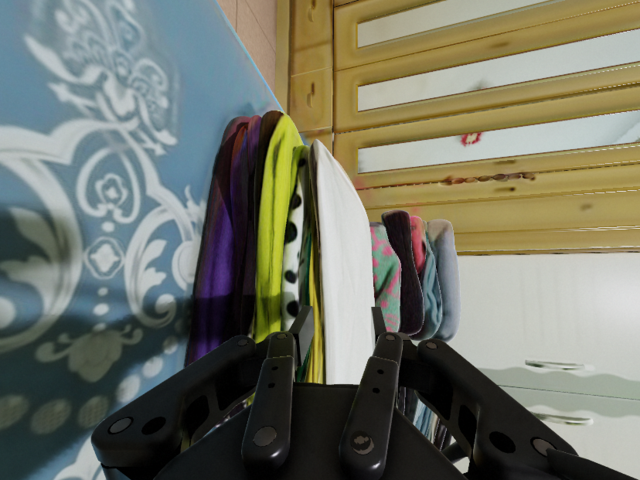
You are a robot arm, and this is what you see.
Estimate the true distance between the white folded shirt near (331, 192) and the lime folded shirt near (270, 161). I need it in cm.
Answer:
6.8 cm
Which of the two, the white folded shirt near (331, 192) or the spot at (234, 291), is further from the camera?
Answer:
the white folded shirt near (331, 192)
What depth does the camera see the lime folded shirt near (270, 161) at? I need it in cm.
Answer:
23.1 cm
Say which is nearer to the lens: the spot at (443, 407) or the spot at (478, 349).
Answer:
the spot at (443, 407)
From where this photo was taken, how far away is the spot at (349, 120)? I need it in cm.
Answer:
111.5 cm
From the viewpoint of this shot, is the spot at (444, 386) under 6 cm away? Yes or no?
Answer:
no
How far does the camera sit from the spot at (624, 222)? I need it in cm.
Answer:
68.1 cm
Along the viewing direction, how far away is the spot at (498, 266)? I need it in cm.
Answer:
76.4 cm
